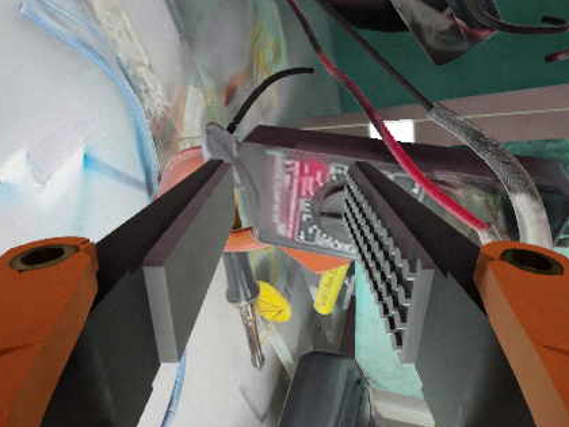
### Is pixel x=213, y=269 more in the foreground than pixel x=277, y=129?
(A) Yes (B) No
(A)

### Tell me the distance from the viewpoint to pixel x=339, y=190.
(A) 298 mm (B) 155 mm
(B)

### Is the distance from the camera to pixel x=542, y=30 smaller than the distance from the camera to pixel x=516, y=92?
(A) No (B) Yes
(B)

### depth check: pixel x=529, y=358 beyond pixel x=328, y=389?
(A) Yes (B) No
(B)

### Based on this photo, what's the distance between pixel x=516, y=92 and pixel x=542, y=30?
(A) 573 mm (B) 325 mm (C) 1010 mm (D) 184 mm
(D)

